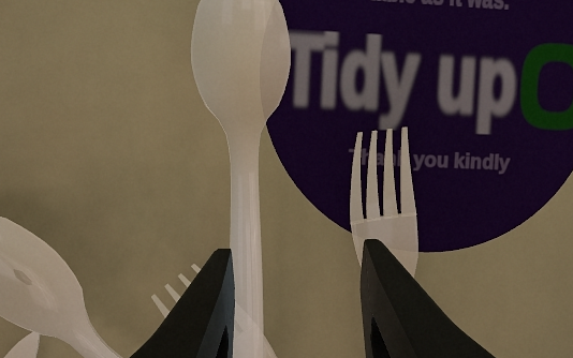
Depth estimate for the white spoon at (236, 64), please.
(1) 275 millimeters (2) 80 millimeters (3) 121 millimeters (4) 182 millimeters
(4) 182 millimeters
Depth estimate for the point at (108, 321), please.
(1) 189 millimeters (2) 289 millimeters
(1) 189 millimeters
Depth estimate for the point at (86, 38), please.
(1) 930 millimeters (2) 309 millimeters (3) 178 millimeters (4) 536 millimeters
(3) 178 millimeters
Depth estimate for the point at (87, 270), please.
(1) 672 millimeters (2) 354 millimeters (3) 186 millimeters (4) 98 millimeters
(3) 186 millimeters
Depth estimate for the point at (141, 162), please.
(1) 108 millimeters (2) 184 millimeters (3) 64 millimeters (4) 314 millimeters
(2) 184 millimeters
Depth estimate for the point at (421, 41), please.
(1) 104 millimeters (2) 190 millimeters
(2) 190 millimeters
Depth reading at the point at (136, 314)?
(1) 394 millimeters (2) 91 millimeters (3) 190 millimeters
(3) 190 millimeters
